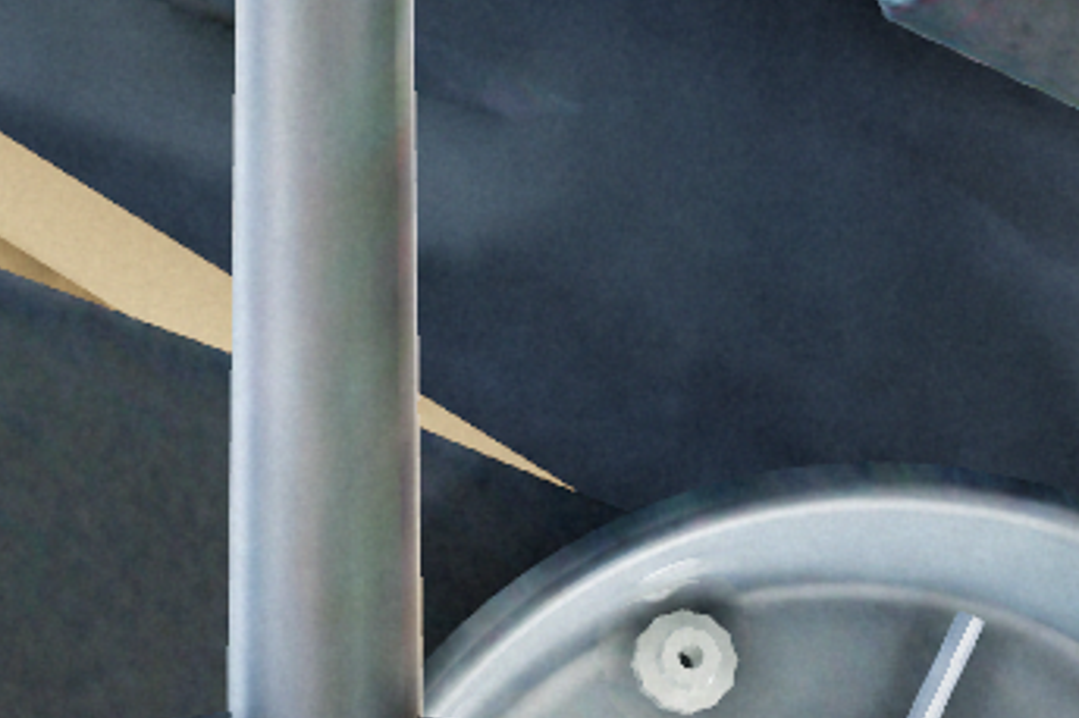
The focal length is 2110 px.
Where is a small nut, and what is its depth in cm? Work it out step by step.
Pixel: (672, 688)
Endpoints: (649, 627), (721, 699)
Size in pixels = √((721 - 649)² + (699 - 627)²) = 102 px
Physical size ≈ 1.4 cm
Depth = focal length · physical size / size in pixels = 2110 · 1.4 / 102 = 29.0 cm
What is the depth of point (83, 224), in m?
0.71
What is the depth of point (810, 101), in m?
0.43
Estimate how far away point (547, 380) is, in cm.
41.9
